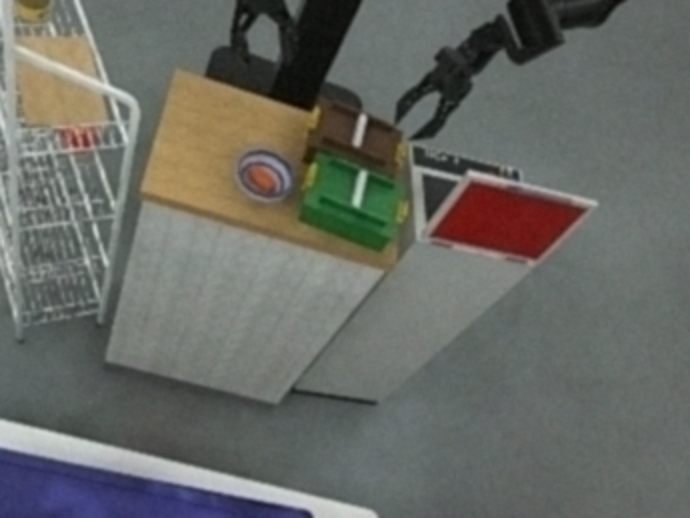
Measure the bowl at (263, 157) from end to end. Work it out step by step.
True span ≈ 12.0 cm
Edge pixels: (238, 162), (289, 188)
Span in the image = sqrt((289 - 238)^2 + (188 - 162)^2) = 57 px
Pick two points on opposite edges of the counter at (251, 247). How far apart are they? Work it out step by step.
True span ≈ 54.3 cm
Edge pixels: (138, 219), (379, 279)
Span in the image = sqrt((379 - 138)^2 + (279 - 219)^2) = 248 px
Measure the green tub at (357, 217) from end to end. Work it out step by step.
True span ≈ 22.3 cm
Edge pixels: (304, 183), (401, 222)
Span in the image = sqrt((401 - 304)^2 + (222 - 183)^2) = 105 px
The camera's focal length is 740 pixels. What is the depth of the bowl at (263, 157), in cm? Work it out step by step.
Depth = focal length * true span / span in the image = 740 * 12.0 / 57 = 155.8 cm
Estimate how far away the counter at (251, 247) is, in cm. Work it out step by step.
Depth = focal length * true span / span in the image = 740 * 54.3 / 248 = 162.0 cm
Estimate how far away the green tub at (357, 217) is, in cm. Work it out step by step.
Depth = focal length * true span / span in the image = 740 * 22.3 / 105 = 157.2 cm
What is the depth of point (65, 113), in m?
1.566
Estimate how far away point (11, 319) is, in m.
2.240
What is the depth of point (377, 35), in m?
3.390
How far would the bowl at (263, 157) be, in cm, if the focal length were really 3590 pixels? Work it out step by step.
Depth = focal length * true span / span in the image = 3590 * 12.0 / 57 = 755.8 cm
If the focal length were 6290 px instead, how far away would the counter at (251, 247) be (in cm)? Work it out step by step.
Depth = focal length * true span / span in the image = 6290 * 54.3 / 248 = 1377.2 cm
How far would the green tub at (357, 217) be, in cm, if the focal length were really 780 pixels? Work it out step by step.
Depth = focal length * true span / span in the image = 780 * 22.3 / 105 = 165.7 cm
